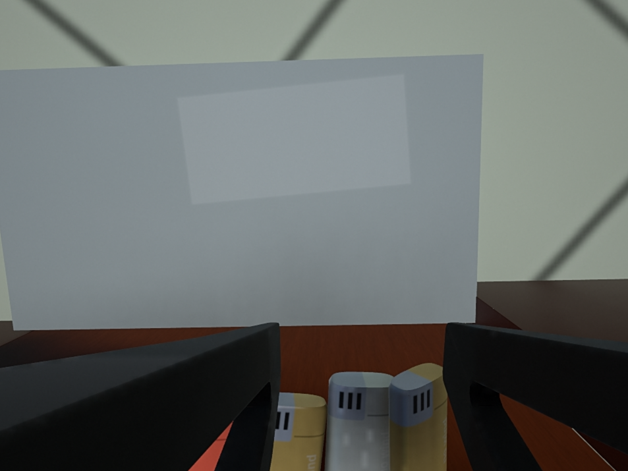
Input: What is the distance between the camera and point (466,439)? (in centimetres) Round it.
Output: 7 centimeters
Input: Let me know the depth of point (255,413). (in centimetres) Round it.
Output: 7 centimeters
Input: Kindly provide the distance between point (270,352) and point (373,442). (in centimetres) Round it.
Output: 8 centimeters
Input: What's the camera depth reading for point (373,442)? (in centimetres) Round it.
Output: 12 centimeters
